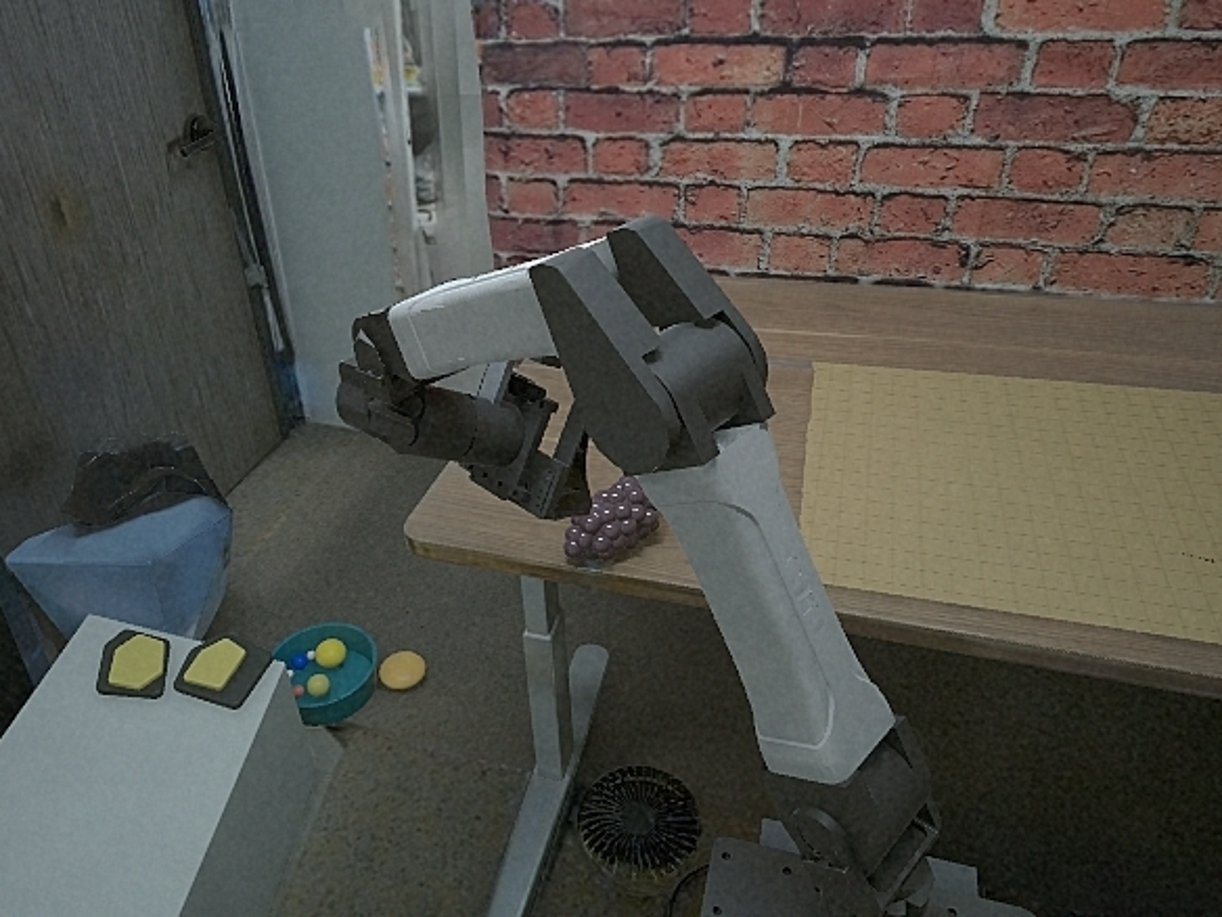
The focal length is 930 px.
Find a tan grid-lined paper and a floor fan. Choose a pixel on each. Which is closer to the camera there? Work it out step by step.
Tan grid-lined paper: at (900, 482), depth ≈ 99.5 cm
Floor fan: at (643, 817), depth ≈ 155.5 cm
Depths: 99.5 < 155.5
Answer: tan grid-lined paper
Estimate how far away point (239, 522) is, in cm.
253.0
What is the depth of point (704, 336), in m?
0.51
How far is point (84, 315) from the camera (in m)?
2.04
